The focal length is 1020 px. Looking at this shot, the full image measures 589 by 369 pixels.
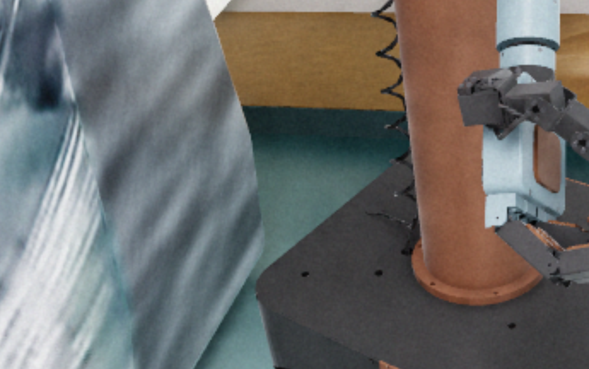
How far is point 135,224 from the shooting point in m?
1.439

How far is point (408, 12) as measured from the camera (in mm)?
1171

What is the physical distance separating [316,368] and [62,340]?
1.140ft

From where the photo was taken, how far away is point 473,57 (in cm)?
116.4

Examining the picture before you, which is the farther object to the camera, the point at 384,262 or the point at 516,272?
the point at 384,262

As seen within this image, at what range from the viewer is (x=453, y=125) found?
1.219m

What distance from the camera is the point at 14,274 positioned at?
1.200 metres

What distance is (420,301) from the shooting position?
137.3 centimetres

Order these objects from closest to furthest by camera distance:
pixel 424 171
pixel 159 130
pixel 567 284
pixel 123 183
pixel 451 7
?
pixel 567 284
pixel 451 7
pixel 424 171
pixel 123 183
pixel 159 130

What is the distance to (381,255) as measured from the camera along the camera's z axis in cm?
147.1

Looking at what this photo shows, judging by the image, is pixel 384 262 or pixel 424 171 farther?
pixel 384 262

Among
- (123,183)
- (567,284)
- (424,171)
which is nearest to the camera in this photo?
(567,284)

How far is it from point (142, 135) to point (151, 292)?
0.224 meters

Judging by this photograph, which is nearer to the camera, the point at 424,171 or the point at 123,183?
the point at 424,171

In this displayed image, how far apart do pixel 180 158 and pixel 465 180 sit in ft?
1.602

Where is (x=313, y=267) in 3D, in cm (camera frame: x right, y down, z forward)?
(2.8, 12.0, 147.5)

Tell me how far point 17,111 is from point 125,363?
40.1 cm

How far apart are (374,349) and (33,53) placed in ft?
1.821

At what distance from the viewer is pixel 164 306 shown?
152.5 centimetres

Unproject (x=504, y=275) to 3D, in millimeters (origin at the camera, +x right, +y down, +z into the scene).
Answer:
(280, 122, 1344)

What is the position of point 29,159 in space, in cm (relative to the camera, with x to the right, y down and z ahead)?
(-31.0, -2.8, 123.2)

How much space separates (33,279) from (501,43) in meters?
0.690

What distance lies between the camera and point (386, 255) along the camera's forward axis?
57.85 inches
